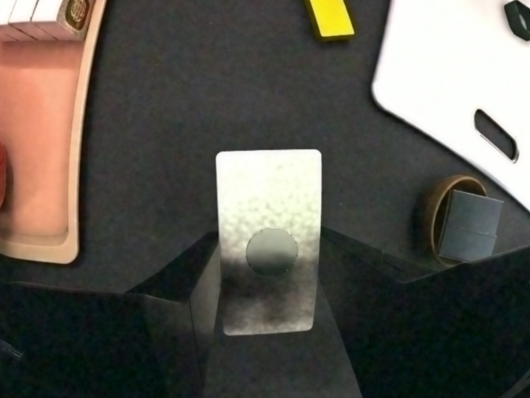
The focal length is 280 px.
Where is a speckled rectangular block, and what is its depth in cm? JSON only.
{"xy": [258, 219], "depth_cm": 9.5}
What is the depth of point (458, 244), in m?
0.14
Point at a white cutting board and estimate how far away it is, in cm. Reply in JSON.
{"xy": [441, 18], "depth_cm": 15.2}
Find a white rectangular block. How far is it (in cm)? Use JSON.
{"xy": [28, 0], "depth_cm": 12.3}
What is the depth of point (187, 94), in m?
0.17
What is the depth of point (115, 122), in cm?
17.4
